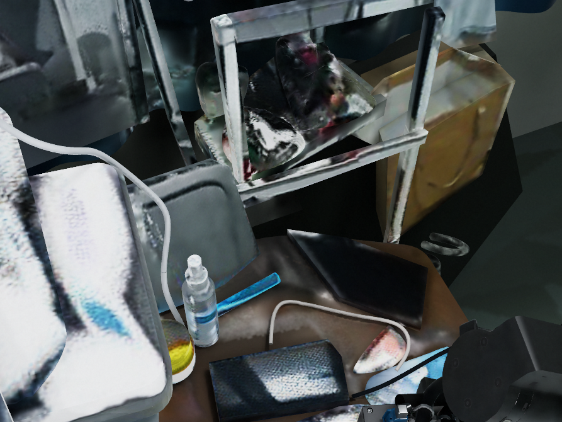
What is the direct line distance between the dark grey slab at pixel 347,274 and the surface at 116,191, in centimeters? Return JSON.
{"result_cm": 28.7}

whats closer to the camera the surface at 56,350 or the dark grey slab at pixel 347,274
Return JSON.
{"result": "surface at 56,350"}

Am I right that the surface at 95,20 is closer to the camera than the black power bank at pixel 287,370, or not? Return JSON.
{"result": false}

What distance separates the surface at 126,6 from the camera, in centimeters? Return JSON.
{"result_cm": 86.5}

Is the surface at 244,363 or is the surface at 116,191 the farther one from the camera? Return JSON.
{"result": "surface at 244,363"}

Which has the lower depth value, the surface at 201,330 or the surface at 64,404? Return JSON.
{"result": "surface at 64,404"}

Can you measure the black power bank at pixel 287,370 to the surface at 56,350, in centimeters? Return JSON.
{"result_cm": 26.4}

